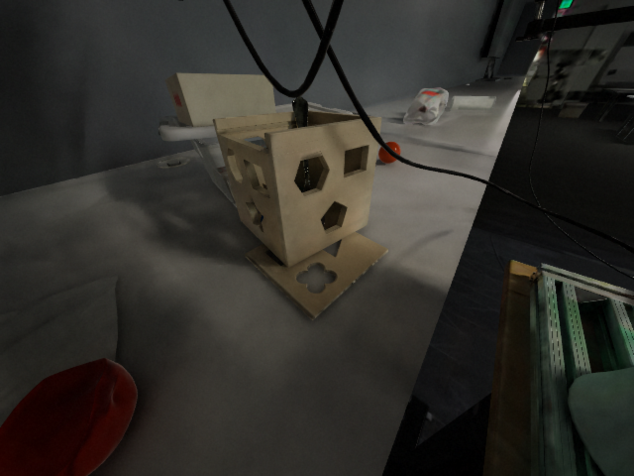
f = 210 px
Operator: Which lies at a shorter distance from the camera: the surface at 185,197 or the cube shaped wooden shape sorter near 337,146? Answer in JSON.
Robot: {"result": "cube shaped wooden shape sorter near 337,146"}
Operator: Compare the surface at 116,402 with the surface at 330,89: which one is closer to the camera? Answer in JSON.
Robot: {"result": "surface at 116,402"}
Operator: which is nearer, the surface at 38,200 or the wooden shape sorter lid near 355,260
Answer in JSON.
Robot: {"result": "wooden shape sorter lid near 355,260"}
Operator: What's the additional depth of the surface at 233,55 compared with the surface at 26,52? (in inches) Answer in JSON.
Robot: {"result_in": 10.5}
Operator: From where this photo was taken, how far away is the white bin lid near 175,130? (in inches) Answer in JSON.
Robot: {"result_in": 11.1}
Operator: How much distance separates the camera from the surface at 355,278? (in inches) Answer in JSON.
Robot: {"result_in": 9.1}
